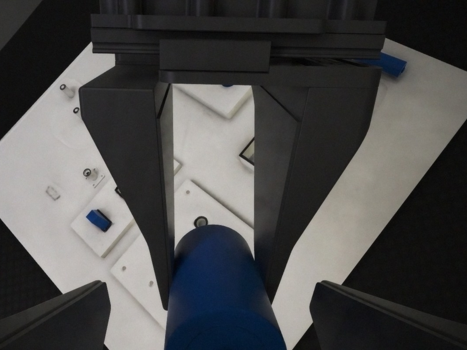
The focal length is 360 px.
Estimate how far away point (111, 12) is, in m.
0.103
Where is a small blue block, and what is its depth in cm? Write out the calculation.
Pixel: (95, 218)
Endpoints: (89, 212), (105, 228)
Size in pixels = sqrt((105 - 89)^2 + (228 - 212)^2) = 23 px
Actual size: about 2.2 cm
Distance from the camera = focal length * actual size / size in pixels = 360 * 2.2 / 23 = 34.4 cm
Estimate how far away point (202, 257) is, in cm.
12.0
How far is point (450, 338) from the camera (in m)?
0.049
